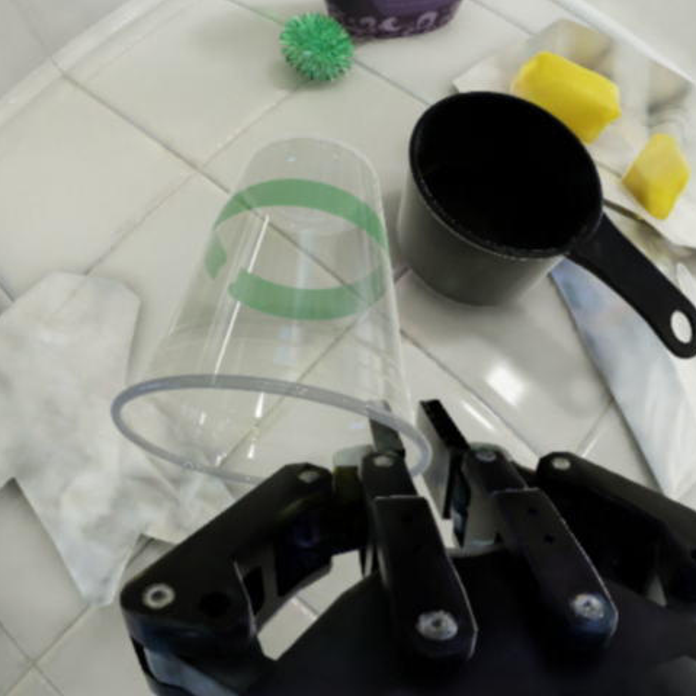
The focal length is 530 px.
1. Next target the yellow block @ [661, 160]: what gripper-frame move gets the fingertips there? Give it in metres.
Right 0.148 meters, up 0.106 meters, forward 0.079 meters.
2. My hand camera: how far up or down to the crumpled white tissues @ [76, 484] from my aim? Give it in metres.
Down 0.036 meters.
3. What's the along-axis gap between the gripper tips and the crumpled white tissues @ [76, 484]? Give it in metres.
0.020 meters.
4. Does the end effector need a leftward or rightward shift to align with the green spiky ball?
Left.
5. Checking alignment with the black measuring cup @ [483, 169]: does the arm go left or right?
Right.
